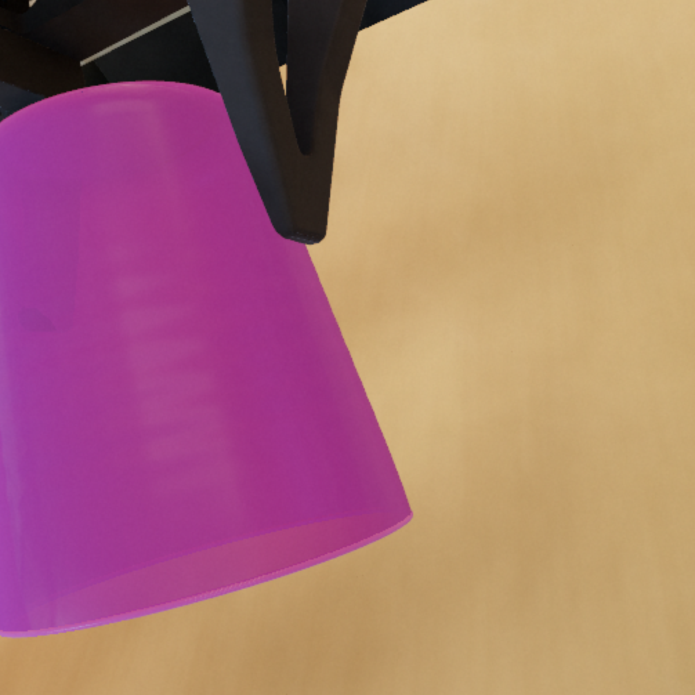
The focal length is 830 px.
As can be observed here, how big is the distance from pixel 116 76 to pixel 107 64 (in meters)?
0.024

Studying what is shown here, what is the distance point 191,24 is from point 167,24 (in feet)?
0.121

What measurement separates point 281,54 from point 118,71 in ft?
0.892

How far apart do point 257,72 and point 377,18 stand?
1.172 metres

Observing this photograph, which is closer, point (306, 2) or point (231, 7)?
point (231, 7)

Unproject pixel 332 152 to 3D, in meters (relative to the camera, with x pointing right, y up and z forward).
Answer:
(-0.003, 0.038, 0.162)

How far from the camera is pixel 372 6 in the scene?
3.971 ft

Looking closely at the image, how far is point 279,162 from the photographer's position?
14.2 cm

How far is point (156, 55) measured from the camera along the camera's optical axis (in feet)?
4.294

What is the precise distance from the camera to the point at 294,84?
0.162 metres

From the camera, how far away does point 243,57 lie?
5.37 inches

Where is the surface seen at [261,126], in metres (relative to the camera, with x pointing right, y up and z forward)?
(-0.014, 0.037, 0.140)

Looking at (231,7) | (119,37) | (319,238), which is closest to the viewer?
(231,7)

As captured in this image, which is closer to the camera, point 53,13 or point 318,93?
point 318,93

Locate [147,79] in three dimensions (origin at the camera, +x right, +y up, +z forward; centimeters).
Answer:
(-32.3, 43.3, 134.0)

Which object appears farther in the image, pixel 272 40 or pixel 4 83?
pixel 4 83

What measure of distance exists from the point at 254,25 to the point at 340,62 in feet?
0.106

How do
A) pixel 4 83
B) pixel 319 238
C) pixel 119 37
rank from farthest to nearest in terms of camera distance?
pixel 119 37
pixel 4 83
pixel 319 238

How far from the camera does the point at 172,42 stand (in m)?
1.289

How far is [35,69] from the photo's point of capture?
0.200 m

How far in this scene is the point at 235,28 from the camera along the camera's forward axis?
13.5cm

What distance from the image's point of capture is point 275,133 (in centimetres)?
14.2

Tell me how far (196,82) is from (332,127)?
1254 millimetres
